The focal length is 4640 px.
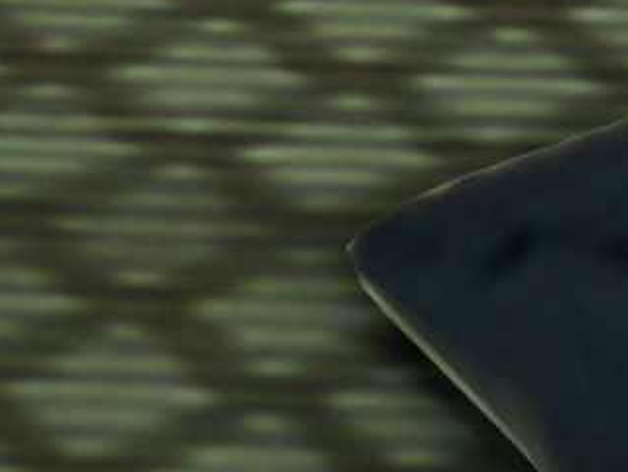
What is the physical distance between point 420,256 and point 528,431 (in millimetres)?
29

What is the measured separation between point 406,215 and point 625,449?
5.0 cm

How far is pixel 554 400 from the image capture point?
52.3 centimetres

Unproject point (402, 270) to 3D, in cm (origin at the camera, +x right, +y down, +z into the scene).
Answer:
(1.0, 0.4, 54.7)

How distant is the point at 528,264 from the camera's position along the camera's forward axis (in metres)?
0.537

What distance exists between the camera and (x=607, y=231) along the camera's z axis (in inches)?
21.15

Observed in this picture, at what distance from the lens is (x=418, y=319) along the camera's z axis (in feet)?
1.782

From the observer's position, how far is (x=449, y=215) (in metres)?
0.547

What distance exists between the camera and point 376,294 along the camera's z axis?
0.550 meters

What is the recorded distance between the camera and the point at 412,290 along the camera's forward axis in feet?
1.787

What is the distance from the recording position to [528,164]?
0.550 meters

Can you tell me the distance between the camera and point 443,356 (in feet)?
1.772

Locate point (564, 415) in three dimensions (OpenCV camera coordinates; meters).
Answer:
(0.028, 0.020, 0.522)

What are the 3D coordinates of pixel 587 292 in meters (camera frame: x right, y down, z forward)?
(0.031, 0.006, 0.531)
